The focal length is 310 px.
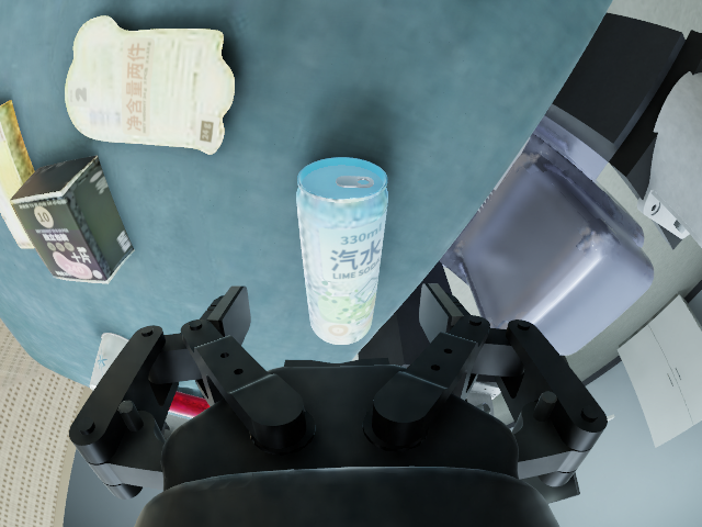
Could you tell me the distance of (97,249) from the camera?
18.3cm

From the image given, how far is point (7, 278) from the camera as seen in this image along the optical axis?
0.252 metres

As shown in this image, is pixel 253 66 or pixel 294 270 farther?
pixel 294 270

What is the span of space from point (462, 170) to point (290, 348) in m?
0.276

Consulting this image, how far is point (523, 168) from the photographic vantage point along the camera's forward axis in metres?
0.339

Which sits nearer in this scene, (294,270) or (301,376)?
(301,376)

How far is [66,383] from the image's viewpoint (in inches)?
25.90

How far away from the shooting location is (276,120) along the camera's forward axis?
171 mm

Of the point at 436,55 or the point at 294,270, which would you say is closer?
the point at 436,55

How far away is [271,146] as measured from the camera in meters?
0.184

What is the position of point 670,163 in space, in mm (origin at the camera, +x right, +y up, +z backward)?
(254, 80, -139)

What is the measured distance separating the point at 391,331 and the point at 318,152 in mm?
339

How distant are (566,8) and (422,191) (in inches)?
6.73

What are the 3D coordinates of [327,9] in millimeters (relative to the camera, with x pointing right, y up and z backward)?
(-13, 136, -125)

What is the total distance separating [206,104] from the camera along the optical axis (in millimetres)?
145

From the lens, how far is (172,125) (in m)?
0.151

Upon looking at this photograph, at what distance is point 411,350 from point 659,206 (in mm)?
367
